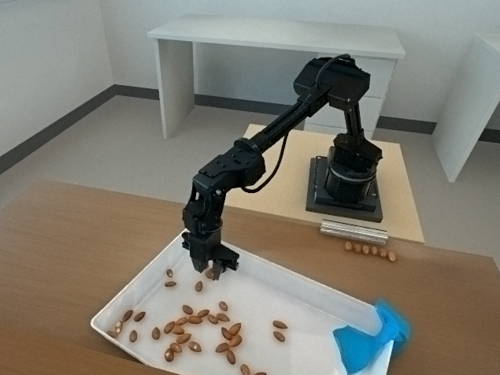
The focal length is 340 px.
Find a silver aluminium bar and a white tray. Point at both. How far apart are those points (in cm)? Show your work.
Silver aluminium bar: pixel (331, 228), depth ~ 66.3 cm
White tray: pixel (342, 349), depth ~ 48.5 cm
Difference across the image ~ 17.5 cm
Depth difference = 66.3 - 48.5 = 17.8 cm
Straight-line distance = sqrt(difference across the image**2 + depth difference**2) = sqrt(17.5**2 + 17.8**2) = 25.0 cm
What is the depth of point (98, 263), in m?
0.610
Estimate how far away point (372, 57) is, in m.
1.868
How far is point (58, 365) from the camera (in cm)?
34.6
